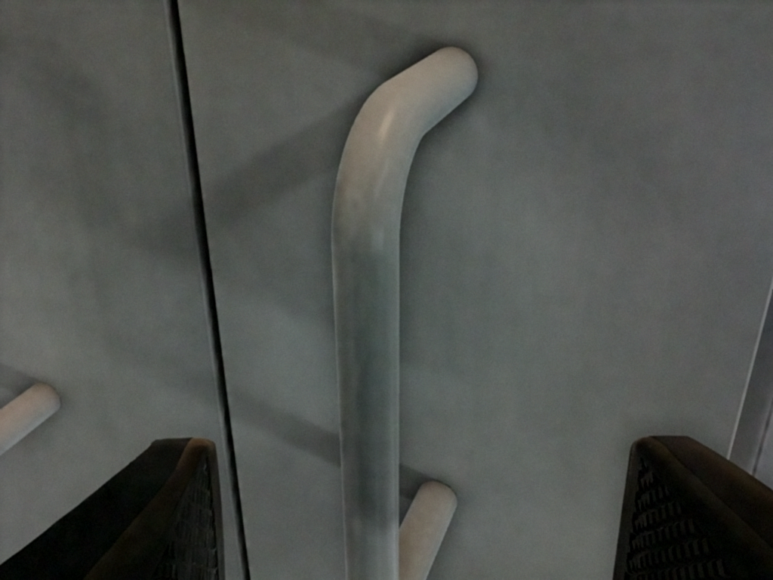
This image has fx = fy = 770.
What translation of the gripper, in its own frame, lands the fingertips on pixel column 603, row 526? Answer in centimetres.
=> right 2.8; down 2.0; forward 2.4
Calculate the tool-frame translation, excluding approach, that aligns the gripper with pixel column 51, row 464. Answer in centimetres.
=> left 6.9; down 3.6
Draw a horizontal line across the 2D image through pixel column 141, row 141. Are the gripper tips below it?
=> yes
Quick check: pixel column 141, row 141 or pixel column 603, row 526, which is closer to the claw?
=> pixel column 603, row 526
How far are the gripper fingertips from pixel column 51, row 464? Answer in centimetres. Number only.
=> 10.0
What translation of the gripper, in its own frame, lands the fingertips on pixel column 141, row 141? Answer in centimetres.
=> left 3.8; up 3.1; forward 4.2
